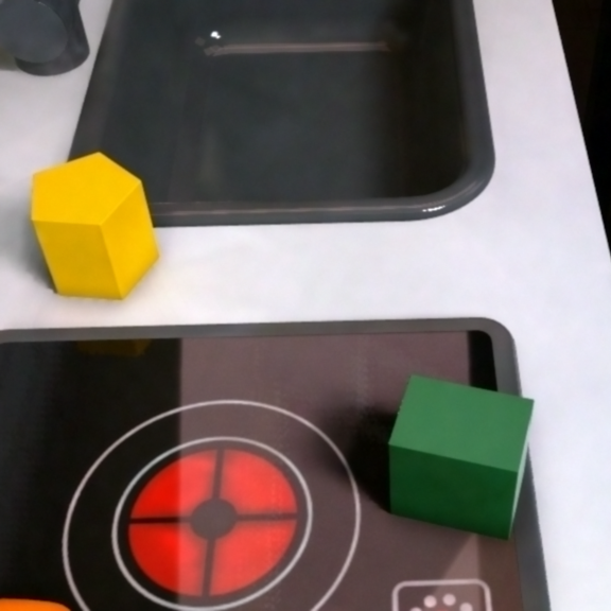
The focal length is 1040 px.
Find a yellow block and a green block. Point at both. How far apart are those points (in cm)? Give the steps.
Yellow block: at (104, 262), depth: about 37.2 cm
Green block: at (432, 450), depth: about 29.2 cm
Offset in the image plane: about 12.8 cm
Depth offset = 37.2 - 29.2 = 8.0 cm
Total distance = sqrt(offset in the image plane^2 + depth offset^2) = sqrt(12.8^2 + 8.0^2) = 15.1 cm
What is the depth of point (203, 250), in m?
0.41
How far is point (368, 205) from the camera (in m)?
0.41
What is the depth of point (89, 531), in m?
0.32
